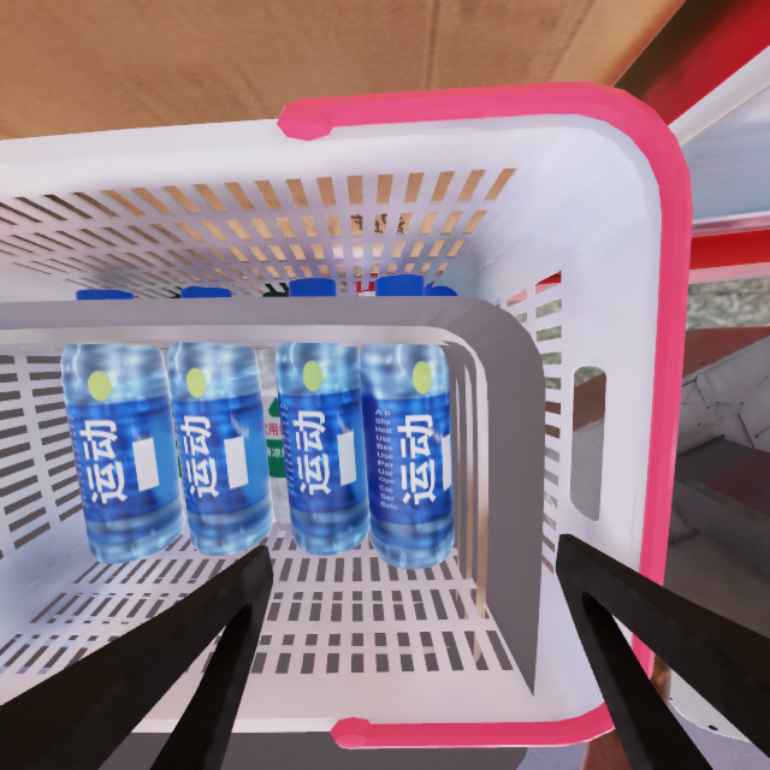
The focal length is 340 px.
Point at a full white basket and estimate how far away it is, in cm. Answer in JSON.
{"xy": [596, 201], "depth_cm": 15.0}
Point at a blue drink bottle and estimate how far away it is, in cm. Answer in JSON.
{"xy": [415, 430], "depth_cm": 23.4}
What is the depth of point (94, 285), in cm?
27.5
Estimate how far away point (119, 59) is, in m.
0.178
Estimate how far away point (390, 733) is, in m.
0.176
